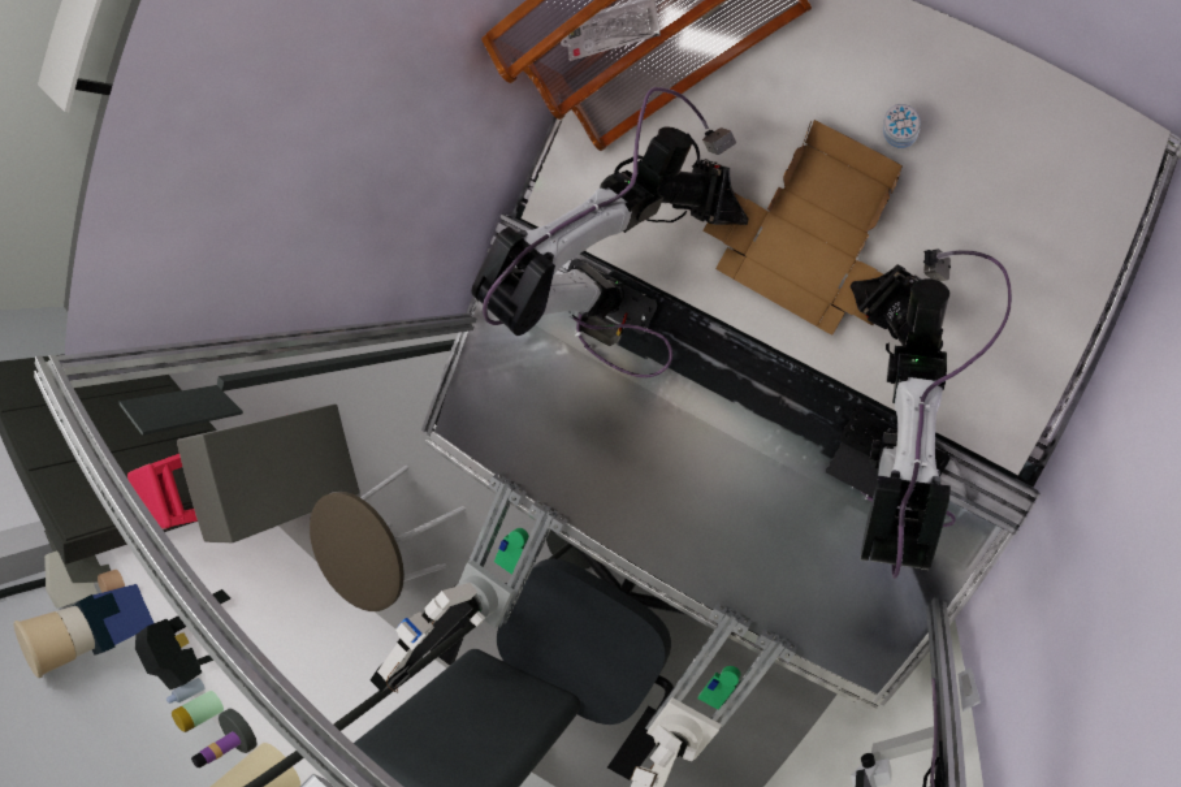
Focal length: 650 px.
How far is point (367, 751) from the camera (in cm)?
121.8
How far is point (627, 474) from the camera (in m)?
1.279
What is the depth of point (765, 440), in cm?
117.8
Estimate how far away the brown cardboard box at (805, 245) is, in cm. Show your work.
Real size ≈ 32.3 cm
Edges: (773, 302), (863, 144)
Size in pixels = √((863 − 773)² + (302 − 144)²) = 182 px
Distance from the camera = focal length × real size / size in pixels = 650 × 32.3 / 182 = 115.4 cm
